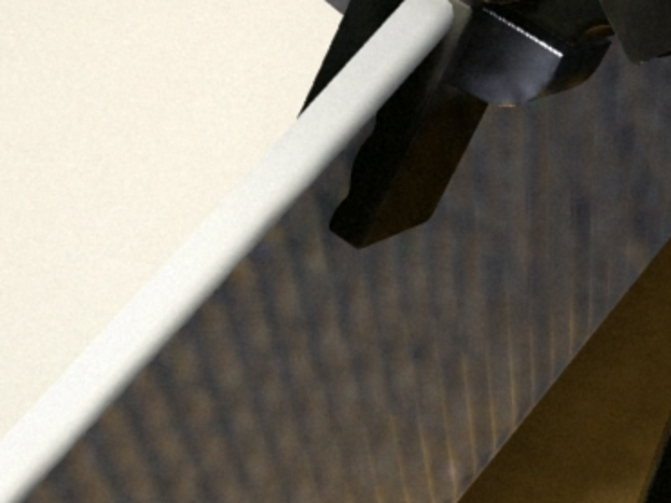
- Guess how far point (606, 368) is from the lens. In centimeters, please. A rough figure will do. Tell me briefly.
- 43 cm or so.
- Guess how far point (670, 382) is from the lens. In centimeters, please. A rough figure will do. Tell me briefly.
- 43 cm or so.
- Guess how far point (487, 161) is from the lens. In centimeters, please. A rough figure will do. Tell me briefly.
- 28 cm or so.
- Guess how far point (425, 219) is from the lens. In centimeters, please. A rough figure will do. Tell me briefly.
- 26 cm or so.
